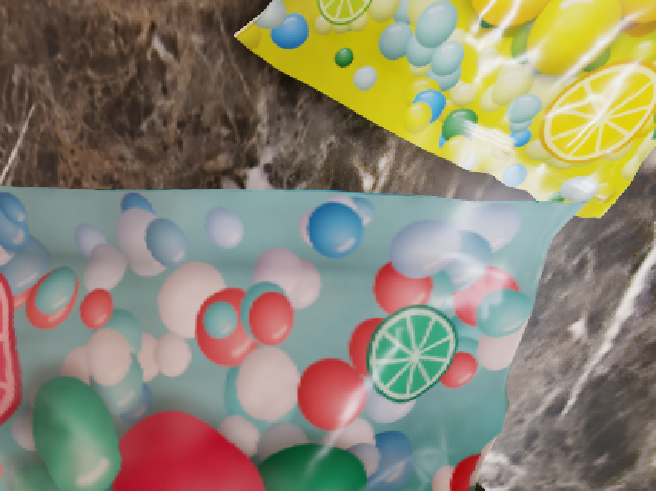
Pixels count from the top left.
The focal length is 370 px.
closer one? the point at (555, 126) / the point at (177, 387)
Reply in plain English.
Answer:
Looks like the point at (177, 387).
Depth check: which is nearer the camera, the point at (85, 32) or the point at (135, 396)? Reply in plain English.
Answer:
The point at (135, 396), it seems.
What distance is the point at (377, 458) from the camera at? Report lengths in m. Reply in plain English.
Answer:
Maybe 0.061 meters.
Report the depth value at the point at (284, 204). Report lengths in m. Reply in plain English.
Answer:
It's roughly 0.054 meters from the lens.
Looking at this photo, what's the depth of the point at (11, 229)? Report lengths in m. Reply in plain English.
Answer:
I'd estimate 0.065 meters.
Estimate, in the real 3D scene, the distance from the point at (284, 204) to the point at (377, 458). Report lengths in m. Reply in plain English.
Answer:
About 0.044 meters, straight-line.
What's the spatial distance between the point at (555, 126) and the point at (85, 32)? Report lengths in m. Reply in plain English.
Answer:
About 0.161 meters apart.
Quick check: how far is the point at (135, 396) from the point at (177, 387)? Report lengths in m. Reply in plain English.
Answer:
Around 0.007 meters, point to point.
